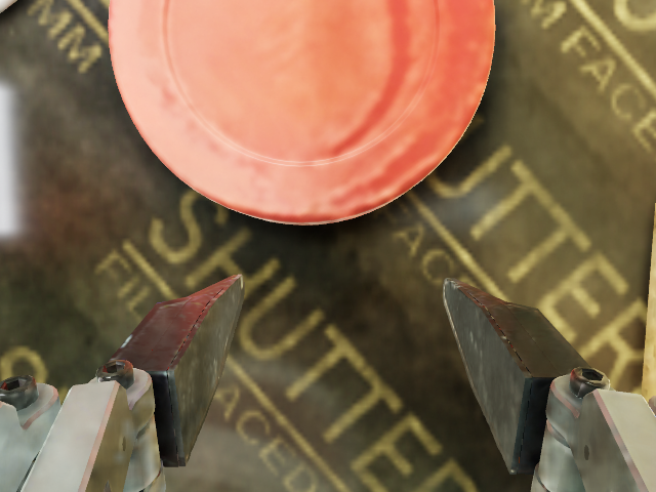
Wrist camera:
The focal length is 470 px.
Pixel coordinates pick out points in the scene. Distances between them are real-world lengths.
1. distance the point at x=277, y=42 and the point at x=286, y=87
1.5 cm or so.
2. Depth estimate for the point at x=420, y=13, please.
Looks like 15.2 cm.
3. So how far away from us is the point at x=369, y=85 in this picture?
I'd say 15.3 cm.
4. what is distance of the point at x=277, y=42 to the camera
Close to 15.3 cm.
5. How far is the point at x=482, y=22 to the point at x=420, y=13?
2.0 cm or so.
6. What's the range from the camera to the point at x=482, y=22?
Roughly 15.1 cm from the viewpoint.
